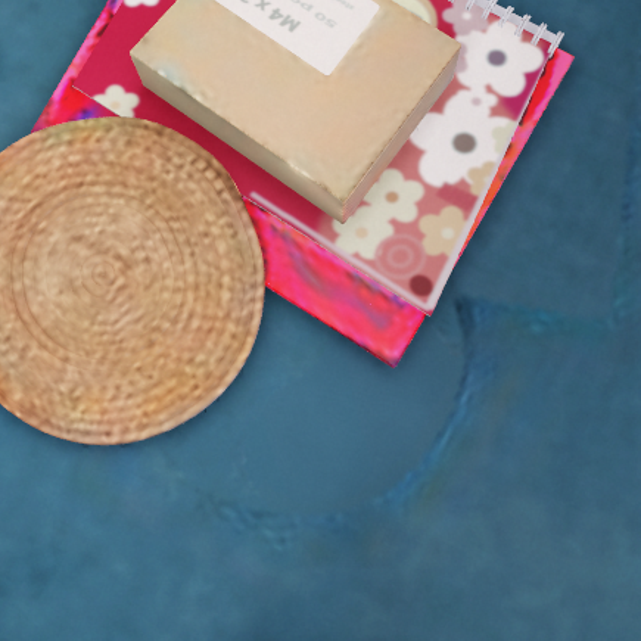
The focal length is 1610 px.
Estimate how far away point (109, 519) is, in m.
0.75
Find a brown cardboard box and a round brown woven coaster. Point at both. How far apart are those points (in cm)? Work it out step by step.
Brown cardboard box: at (291, 74), depth ≈ 72.3 cm
Round brown woven coaster: at (155, 265), depth ≈ 76.5 cm
Offset in the image plane ≈ 10.8 cm
Depth offset = 76.5 - 72.3 = 4.2 cm
Straight-line distance = √(offset in the image plane² + depth offset²) = √(10.8² + 4.2²) = 11.6 cm
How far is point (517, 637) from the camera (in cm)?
72.1
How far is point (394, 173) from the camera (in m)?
0.76
